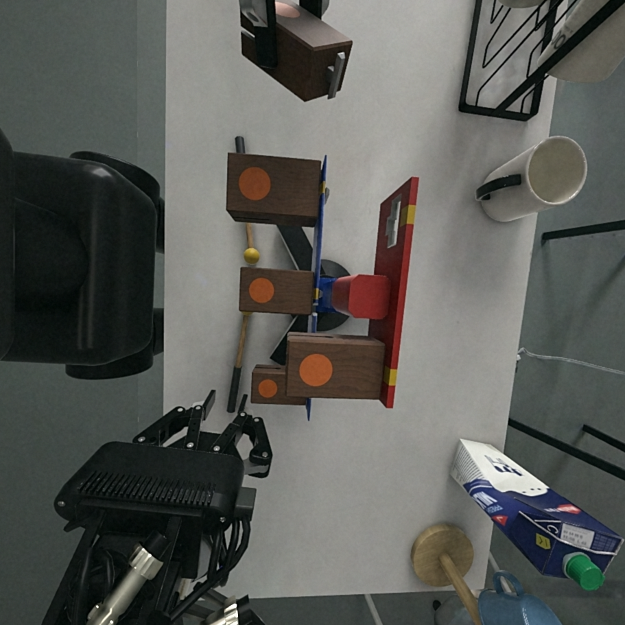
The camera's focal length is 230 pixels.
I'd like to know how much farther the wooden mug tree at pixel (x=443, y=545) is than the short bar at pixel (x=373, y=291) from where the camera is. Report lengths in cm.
26.1 centimetres
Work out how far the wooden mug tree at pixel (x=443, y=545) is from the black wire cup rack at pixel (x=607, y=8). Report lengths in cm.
74.7 centimetres
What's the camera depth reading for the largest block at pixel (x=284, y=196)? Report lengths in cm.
22.5 centimetres
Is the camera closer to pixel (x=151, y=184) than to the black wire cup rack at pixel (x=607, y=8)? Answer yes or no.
no
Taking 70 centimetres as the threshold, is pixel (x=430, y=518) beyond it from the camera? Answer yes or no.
no
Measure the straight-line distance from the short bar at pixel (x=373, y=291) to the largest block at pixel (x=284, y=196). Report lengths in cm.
14.0 centimetres
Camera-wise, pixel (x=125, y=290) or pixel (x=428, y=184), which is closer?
pixel (x=125, y=290)
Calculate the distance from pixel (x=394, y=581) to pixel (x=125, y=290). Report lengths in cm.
68.7 centimetres
